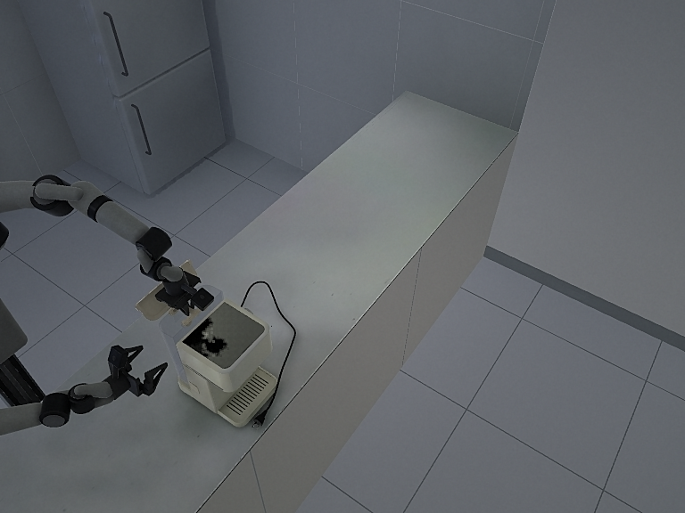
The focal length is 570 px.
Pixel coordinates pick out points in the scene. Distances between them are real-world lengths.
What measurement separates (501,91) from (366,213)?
2.795ft

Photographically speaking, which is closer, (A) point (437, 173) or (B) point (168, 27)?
(A) point (437, 173)

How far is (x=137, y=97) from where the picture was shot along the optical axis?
2.964 meters

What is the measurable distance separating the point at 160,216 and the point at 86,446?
6.346ft

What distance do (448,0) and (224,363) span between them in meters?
1.769

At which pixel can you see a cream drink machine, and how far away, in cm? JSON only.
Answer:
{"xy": [226, 390], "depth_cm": 143.1}

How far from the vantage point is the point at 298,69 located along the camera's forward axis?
3.082 meters

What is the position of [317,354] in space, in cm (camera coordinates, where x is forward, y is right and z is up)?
(174.4, -7.7, -29.6)

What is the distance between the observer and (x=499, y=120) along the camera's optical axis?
100.32 inches

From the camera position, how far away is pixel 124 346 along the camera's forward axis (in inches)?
69.12

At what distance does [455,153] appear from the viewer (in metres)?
2.418

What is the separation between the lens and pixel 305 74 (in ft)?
10.075

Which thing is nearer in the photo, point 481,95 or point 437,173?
point 437,173

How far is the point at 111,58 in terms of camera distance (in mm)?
2735

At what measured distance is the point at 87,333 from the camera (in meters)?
2.745

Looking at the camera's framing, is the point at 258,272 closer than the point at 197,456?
No

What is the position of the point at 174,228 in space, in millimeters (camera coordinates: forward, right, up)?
(3230, -945, 158)

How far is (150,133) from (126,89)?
1.009 feet

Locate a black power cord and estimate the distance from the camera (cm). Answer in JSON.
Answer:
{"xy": [261, 419], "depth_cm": 156.8}
